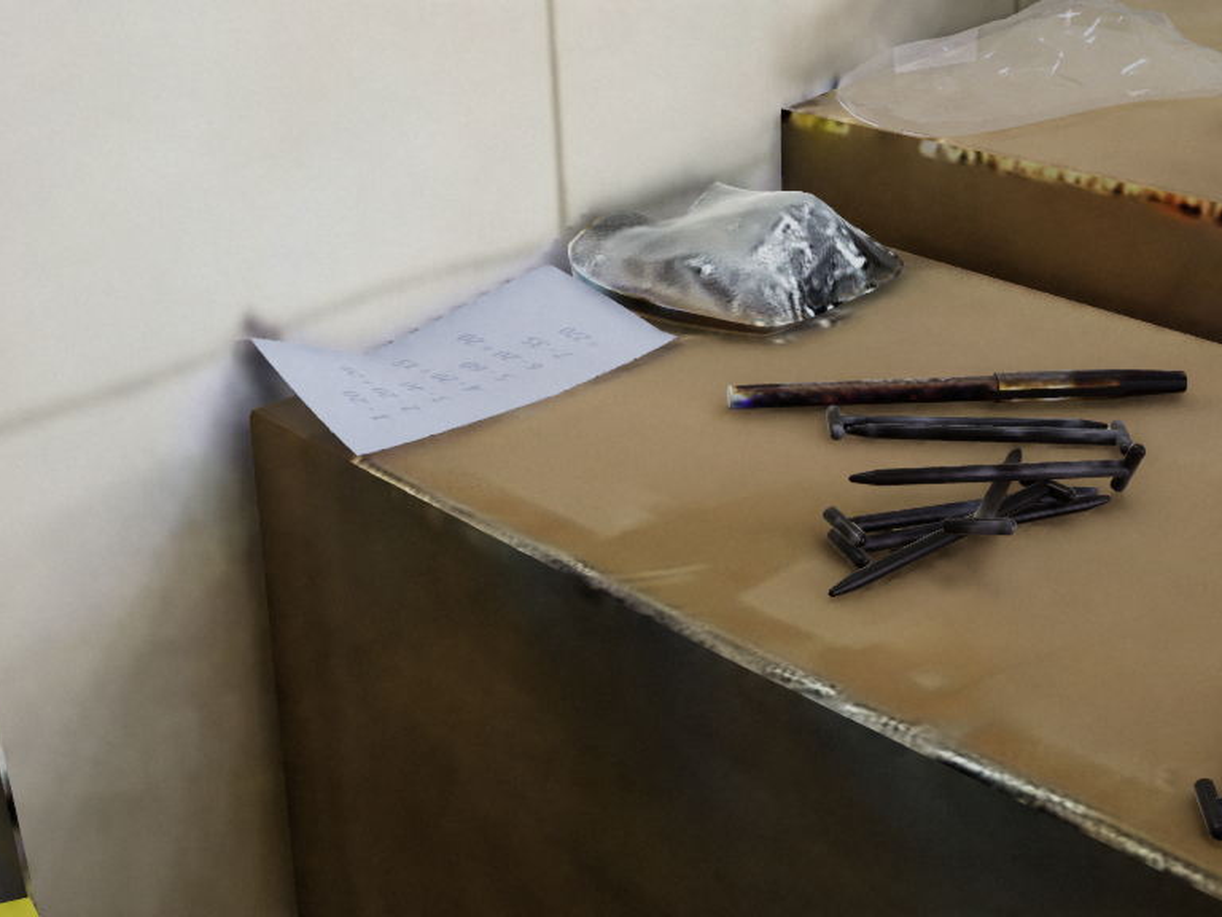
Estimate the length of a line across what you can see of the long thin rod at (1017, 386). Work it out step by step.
True size ≈ 15.3 cm
Edges: (727, 399), (1186, 380)
Size in the image = √((1186 − 727)² + (399 − 380)²) = 459 px
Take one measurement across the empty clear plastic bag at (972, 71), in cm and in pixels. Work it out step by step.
True size ≈ 15.3 cm
Edges: (835, 93), (1185, 39)
Size in the image = √((1185 − 835)² + (93 − 39)²) = 354 px
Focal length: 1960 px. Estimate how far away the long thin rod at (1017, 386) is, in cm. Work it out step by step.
Depth = focal length × true size ÷ size in the image = 1960 × 15.3 ÷ 459 = 65.3 cm
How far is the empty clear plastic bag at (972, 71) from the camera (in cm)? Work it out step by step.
Depth = focal length × true size ÷ size in the image = 1960 × 15.3 ÷ 354 = 84.7 cm
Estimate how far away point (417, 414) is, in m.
0.630
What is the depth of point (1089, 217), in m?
0.735
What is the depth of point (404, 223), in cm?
68.1
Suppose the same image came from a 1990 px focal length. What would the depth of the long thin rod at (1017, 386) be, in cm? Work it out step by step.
Depth = focal length × true size ÷ size in the image = 1990 × 15.3 ÷ 459 = 66.3 cm
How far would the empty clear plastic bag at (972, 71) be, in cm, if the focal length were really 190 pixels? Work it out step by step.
Depth = focal length × true size ÷ size in the image = 190 × 15.3 ÷ 354 = 8.2 cm
